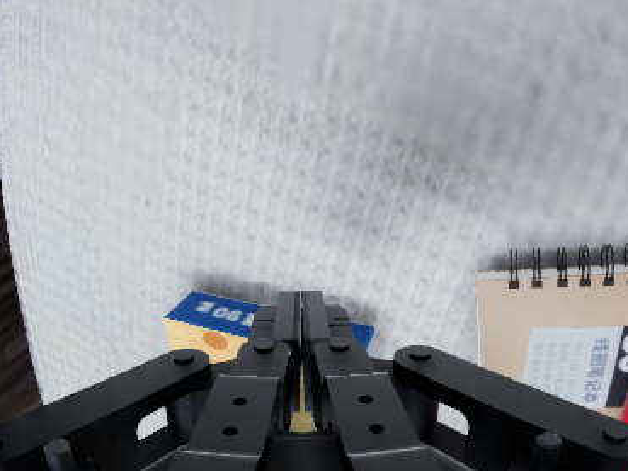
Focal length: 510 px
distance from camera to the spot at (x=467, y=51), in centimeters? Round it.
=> Somewhere near 15 centimeters.
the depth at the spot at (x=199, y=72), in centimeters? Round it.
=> Roughly 18 centimeters from the viewpoint.
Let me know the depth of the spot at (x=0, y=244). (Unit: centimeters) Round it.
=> That's 48 centimeters.
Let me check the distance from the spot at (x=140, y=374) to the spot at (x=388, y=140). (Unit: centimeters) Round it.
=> Estimated: 11 centimeters.
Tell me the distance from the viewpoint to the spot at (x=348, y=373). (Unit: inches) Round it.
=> Roughly 4 inches from the viewpoint.
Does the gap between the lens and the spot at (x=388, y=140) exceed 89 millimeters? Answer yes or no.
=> yes
